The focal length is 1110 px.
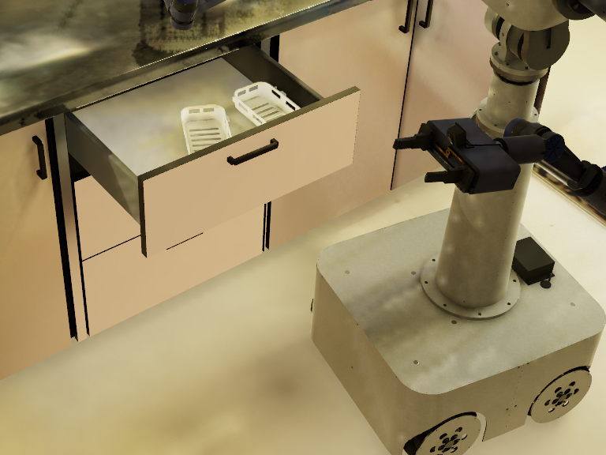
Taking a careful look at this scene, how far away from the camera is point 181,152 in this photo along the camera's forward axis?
8.490 ft

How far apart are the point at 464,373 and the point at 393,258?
40.4cm

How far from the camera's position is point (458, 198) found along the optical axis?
8.422ft

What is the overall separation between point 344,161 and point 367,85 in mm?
483

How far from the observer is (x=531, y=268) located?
9.158 feet

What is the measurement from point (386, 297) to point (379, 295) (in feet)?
0.053

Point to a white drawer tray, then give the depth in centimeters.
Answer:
(252, 100), 275.2 centimeters

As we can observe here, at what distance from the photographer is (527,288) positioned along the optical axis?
2.793 metres

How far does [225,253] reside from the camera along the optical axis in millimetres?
3081

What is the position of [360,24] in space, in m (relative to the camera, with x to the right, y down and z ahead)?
(0.152, -0.531, 2.898)

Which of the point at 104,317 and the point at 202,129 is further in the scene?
the point at 104,317

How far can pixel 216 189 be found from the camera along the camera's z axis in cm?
240.4

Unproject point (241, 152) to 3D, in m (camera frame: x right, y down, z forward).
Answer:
(-0.132, -0.161, 2.390)

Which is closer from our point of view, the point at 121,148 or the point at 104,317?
the point at 121,148

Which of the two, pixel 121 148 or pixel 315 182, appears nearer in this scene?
pixel 121 148

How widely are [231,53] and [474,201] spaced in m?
0.765

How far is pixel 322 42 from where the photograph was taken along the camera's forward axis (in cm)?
284.1

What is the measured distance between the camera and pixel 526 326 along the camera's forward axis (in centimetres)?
269.3
